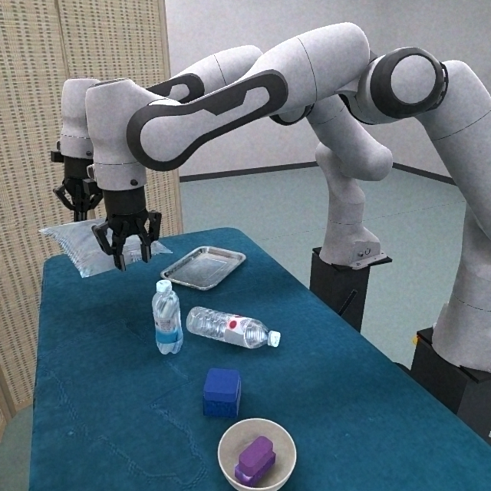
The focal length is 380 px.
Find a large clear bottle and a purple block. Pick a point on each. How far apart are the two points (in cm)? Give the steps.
Large clear bottle: pixel (196, 321), depth ≈ 87.7 cm
Purple block: pixel (251, 466), depth ≈ 55.3 cm
Offset in the image plane ≈ 18.9 cm
Depth offset = 87.7 - 55.3 = 32.4 cm
Distance = √(offset in the image plane² + depth offset²) = √(18.9² + 32.4²) = 37.5 cm
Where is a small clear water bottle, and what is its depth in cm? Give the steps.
Location: (169, 340)
Edges: (155, 322), (180, 319)
Size in the image = √((180 - 155)² + (322 - 319)²) = 25 px
True size ≈ 5.3 cm
Depth = focal length × true size / size in the image = 380 × 5.3 / 25 = 80.6 cm
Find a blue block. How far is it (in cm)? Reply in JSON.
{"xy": [216, 382], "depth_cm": 69.7}
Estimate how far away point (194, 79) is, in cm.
82.0
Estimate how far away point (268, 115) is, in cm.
61.3
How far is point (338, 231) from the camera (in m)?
1.20
